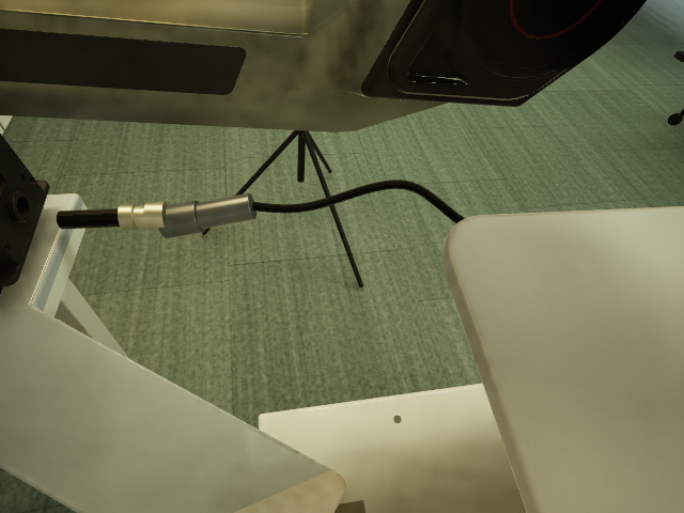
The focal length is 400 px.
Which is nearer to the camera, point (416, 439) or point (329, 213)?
point (416, 439)

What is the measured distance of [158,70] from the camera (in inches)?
5.58

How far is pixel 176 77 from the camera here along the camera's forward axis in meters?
0.14

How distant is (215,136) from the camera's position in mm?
1555

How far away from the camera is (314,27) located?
5.35 inches

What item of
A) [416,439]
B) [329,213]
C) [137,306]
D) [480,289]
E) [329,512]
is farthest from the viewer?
[329,213]

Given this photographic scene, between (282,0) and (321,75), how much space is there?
3.5 cm

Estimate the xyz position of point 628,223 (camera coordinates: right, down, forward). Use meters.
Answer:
(0.170, -0.019, 0.236)

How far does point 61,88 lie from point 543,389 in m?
0.22

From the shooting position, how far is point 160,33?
13.2cm

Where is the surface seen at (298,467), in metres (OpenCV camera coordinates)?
(-0.028, 0.135, 0.254)

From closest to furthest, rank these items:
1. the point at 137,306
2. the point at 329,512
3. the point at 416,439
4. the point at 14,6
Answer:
the point at 14,6 → the point at 329,512 → the point at 416,439 → the point at 137,306

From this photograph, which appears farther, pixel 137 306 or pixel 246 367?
pixel 137 306

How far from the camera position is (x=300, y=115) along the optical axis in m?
0.16

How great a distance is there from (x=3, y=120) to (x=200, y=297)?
77.4cm

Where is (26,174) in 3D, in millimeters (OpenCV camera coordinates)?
(-188, -49, 237)

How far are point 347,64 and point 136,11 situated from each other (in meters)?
0.07

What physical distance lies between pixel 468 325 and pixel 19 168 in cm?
26.5

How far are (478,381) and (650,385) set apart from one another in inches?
36.56

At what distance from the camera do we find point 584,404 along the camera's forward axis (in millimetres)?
168

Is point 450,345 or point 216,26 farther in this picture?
point 450,345

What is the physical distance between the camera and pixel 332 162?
152.7 cm

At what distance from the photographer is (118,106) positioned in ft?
0.50
